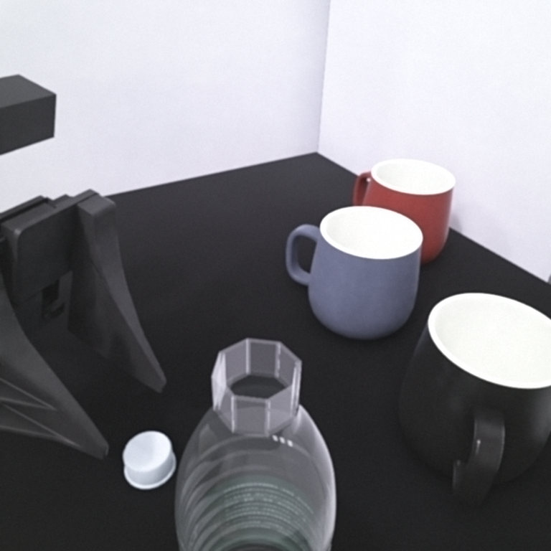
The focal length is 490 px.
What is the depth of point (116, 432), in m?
0.341
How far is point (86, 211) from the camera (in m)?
0.270
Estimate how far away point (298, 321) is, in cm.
44.3
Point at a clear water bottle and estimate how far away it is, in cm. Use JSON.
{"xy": [271, 474], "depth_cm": 14.1}
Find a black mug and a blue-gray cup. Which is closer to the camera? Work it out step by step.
Black mug: at (498, 395), depth ≈ 26.7 cm
Blue-gray cup: at (371, 289), depth ≈ 38.3 cm
Compare the depths: 26.7 < 38.3
Closer to the camera: black mug
